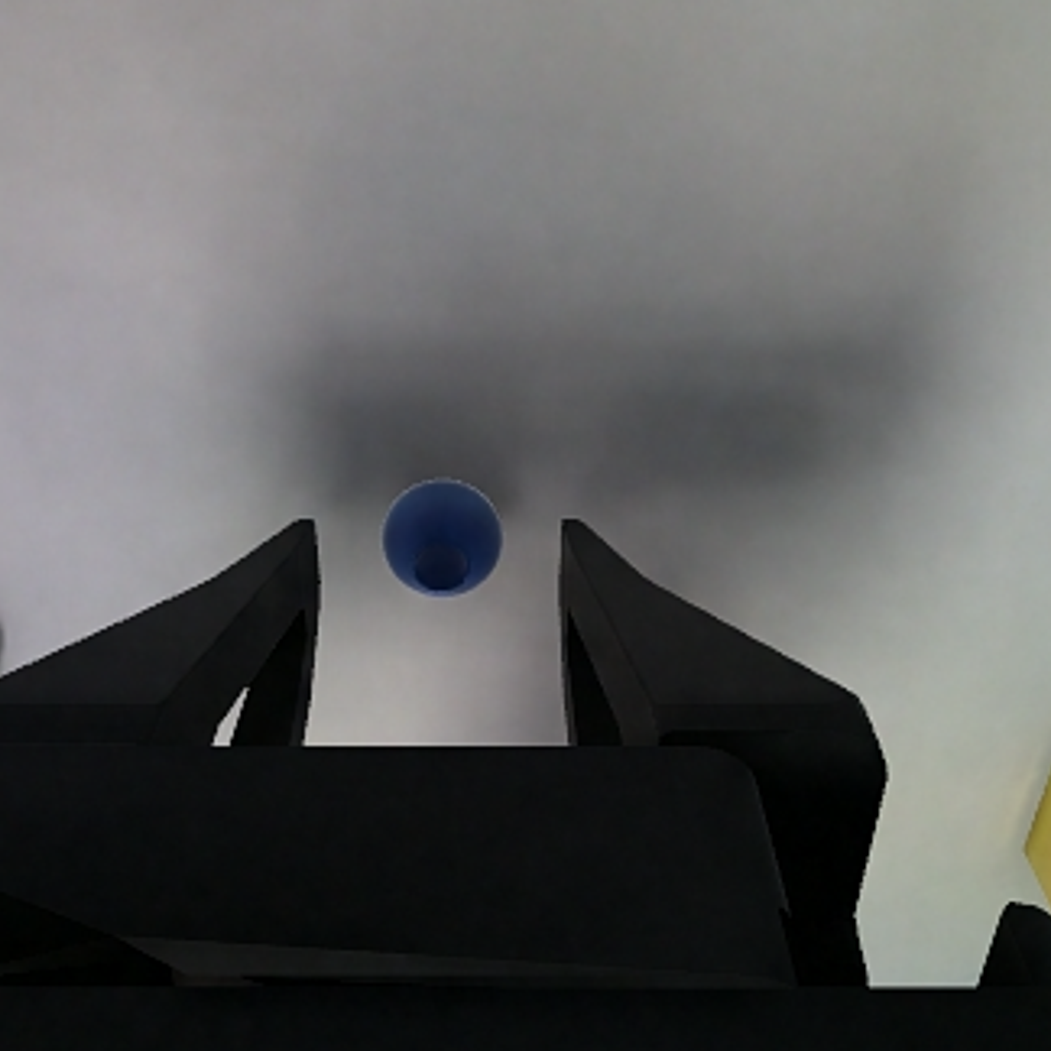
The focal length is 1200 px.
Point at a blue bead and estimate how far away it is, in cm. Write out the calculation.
Pixel: (420, 527)
Opposite edges: (383, 538), (501, 538)
Size in pixels = 501 − 383 = 118 px
True size ≈ 1.8 cm
Distance = focal length × true size / size in pixels = 1200 × 1.8 / 118 = 18.3 cm
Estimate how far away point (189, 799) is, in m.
0.097
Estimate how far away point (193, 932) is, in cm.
9.0
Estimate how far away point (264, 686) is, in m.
0.164
